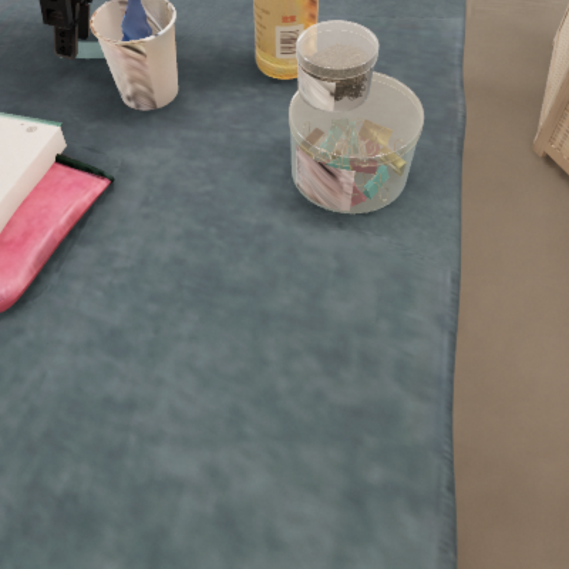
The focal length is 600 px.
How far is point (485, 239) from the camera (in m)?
1.372
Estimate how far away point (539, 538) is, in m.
0.993
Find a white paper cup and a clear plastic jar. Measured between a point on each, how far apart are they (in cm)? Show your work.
White paper cup: at (133, 73), depth ~ 53.9 cm
Clear plastic jar: at (370, 192), depth ~ 46.5 cm
Offset across the image ~ 23.0 cm
Depth offset = 53.9 - 46.5 = 7.4 cm
Straight-line distance = sqrt(offset across the image**2 + depth offset**2) = sqrt(23.0**2 + 7.4**2) = 24.2 cm
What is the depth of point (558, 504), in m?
1.024
